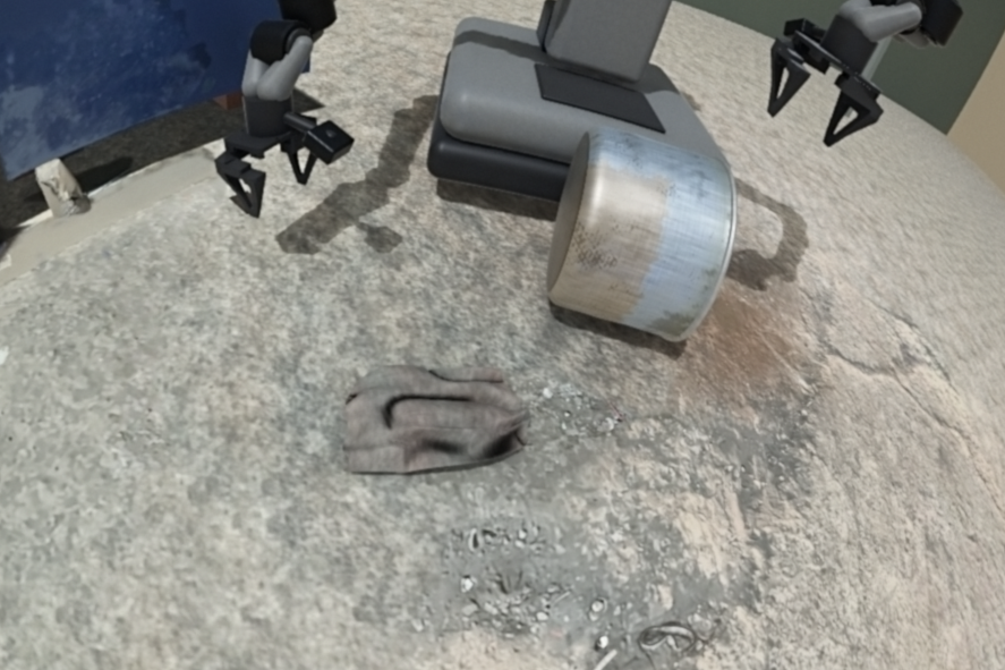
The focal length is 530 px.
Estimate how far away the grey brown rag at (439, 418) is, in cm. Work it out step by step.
Actual span ~ 20.1 cm
Edge pixels: (345, 418), (531, 418)
Apparent span = 531 - 345 = 186 px
Depth = focal length * actual span / apparent span = 530 * 20.1 / 186 = 57.3 cm
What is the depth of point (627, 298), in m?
0.568
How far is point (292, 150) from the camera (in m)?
0.566
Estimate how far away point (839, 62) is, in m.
0.360
